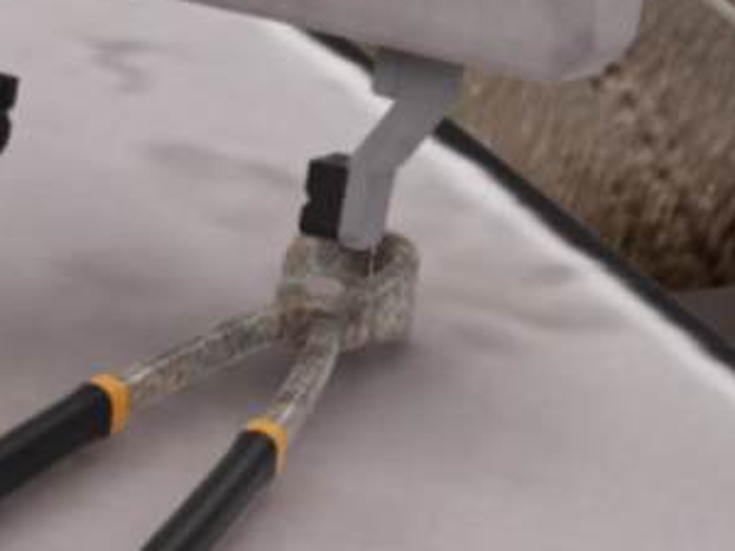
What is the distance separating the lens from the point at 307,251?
1.318m

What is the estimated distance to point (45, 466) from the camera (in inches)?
48.45

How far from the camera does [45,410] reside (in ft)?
4.060

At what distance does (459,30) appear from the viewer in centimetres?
122.8

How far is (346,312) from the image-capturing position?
129.8 cm

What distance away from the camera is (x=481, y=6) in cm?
122.6

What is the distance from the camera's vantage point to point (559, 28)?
1.219 meters

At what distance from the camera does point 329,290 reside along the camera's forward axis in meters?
1.304

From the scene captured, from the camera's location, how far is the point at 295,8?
48.86 inches
